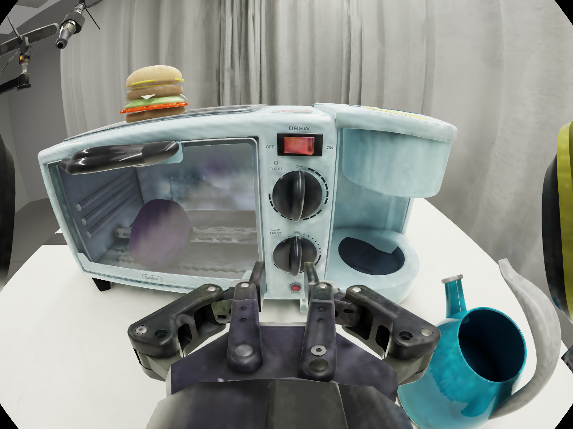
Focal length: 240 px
the toy hamburger left or right of hand	Left.
fingertip-nearest of the surface at <130, 308>, the surface at <361, 220>	The surface at <361, 220>.
gripper-frame in-plane TCP move to the surface at <118, 269>	19.1 centimetres to the left, 2.8 centimetres down.
end effector to the toy hamburger axial	4.4 centimetres.
